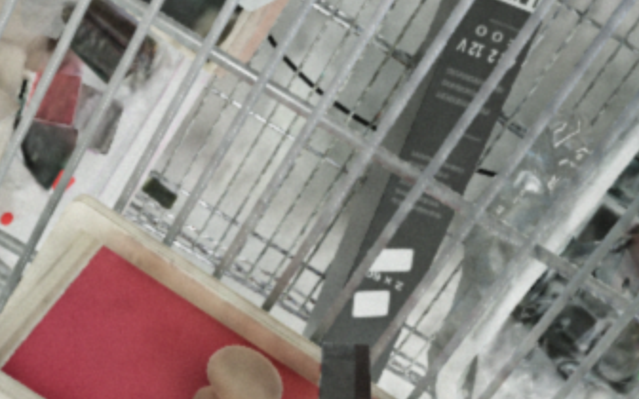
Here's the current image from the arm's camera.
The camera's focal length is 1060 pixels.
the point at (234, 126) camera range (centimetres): 33.9
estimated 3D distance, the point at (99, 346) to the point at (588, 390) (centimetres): 65.6
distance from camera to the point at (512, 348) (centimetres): 87.1
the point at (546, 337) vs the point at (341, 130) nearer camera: point at (341, 130)
